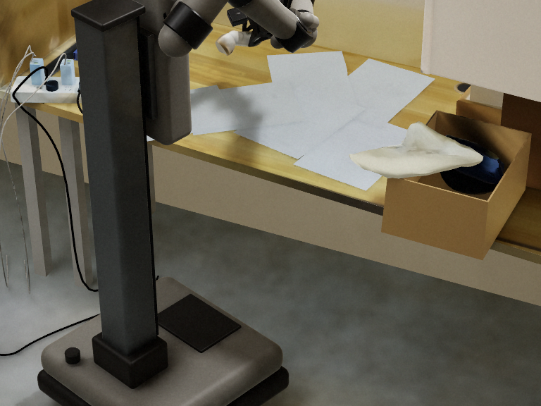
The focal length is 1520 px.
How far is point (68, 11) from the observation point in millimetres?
4267

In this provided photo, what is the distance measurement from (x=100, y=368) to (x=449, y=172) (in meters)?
1.04

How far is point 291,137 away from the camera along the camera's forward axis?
152.78 inches

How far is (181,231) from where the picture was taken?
4.74 meters

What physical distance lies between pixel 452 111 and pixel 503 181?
0.57 meters

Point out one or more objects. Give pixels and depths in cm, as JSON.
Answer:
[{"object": "small bent whitish tube", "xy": [225, 46], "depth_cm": 392.0}, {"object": "light blue-grey paper sheet", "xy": [277, 103], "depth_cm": 401.6}, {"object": "white bag", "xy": [409, 157], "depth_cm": 348.3}, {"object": "pale blue-grey sheet", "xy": [382, 94], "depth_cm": 405.4}]

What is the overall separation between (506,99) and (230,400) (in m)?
1.04

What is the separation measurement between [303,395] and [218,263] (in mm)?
639

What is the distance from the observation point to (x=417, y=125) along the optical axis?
11.747 ft

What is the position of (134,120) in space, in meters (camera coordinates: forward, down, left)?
(3.473, -0.190, 0.311)

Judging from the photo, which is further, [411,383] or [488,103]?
[411,383]

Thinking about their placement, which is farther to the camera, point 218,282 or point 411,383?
point 218,282

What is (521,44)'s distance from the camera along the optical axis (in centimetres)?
341.5

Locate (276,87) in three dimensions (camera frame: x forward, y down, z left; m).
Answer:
(4.084, -0.312, -0.016)

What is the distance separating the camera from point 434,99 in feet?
13.24

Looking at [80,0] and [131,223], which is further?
[80,0]

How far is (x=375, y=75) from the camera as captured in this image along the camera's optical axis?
13.565 feet

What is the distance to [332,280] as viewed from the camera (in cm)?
453.9
